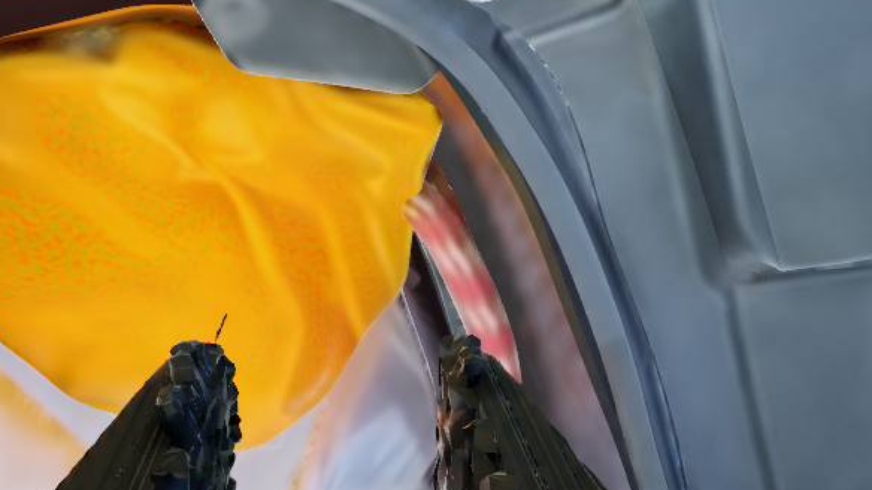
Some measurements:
* **measured fingertip distance to the spot at (850, 91):** 132 millimetres
* **measured fingertip distance to the spot at (445, 259):** 171 millimetres
